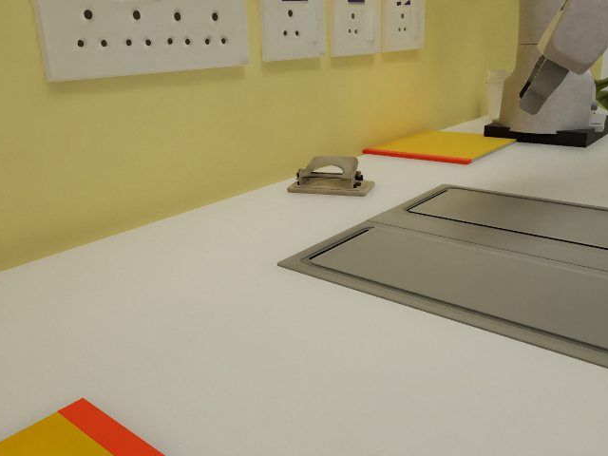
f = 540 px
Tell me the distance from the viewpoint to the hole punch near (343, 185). 681 millimetres
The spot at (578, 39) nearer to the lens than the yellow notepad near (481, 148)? Yep
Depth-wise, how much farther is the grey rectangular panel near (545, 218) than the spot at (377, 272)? 102 millimetres
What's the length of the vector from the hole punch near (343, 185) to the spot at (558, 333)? 379 millimetres
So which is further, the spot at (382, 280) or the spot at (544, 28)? The spot at (544, 28)
